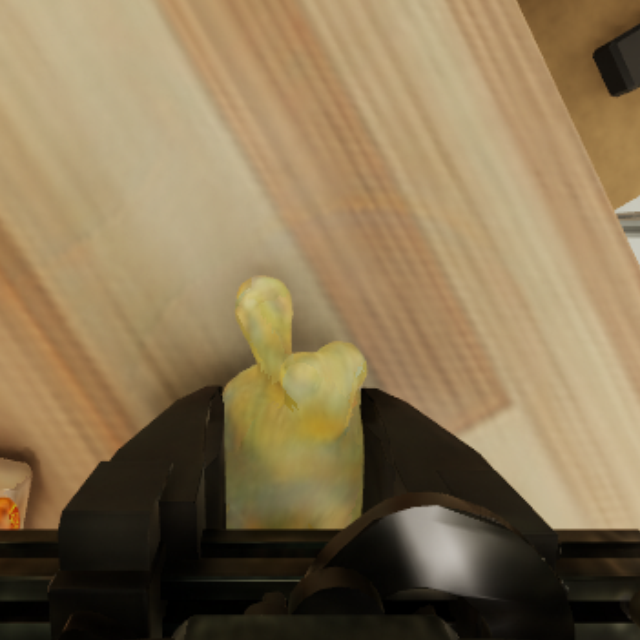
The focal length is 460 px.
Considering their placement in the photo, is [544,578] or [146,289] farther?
[146,289]

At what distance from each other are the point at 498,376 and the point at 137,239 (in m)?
0.10

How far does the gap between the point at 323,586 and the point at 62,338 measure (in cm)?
9.7

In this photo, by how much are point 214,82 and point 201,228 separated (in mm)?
35

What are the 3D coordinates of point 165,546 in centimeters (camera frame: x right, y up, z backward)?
(-2.1, -3.0, -6.1)

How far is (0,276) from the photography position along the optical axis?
11.0 centimetres

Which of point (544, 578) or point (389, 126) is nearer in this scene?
point (544, 578)

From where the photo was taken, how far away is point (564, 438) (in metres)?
0.14

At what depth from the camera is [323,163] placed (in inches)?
4.53

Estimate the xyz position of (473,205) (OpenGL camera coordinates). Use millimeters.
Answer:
(38, 29, -122)

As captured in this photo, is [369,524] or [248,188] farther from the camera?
[248,188]

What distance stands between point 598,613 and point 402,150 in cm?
9.6

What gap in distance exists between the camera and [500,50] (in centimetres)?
11.6

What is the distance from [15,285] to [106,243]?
26mm

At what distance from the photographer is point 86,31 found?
102 mm

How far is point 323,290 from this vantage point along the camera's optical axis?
12.1cm

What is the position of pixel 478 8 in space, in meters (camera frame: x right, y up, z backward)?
(0.038, 0.075, -0.113)

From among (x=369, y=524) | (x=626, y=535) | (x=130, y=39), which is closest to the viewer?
(x=369, y=524)

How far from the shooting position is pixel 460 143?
0.12 metres

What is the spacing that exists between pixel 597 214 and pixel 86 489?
131mm

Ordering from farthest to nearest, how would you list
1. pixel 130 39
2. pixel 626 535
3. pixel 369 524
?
1. pixel 130 39
2. pixel 626 535
3. pixel 369 524

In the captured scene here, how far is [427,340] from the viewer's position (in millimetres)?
127

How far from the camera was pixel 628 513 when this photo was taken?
144 mm
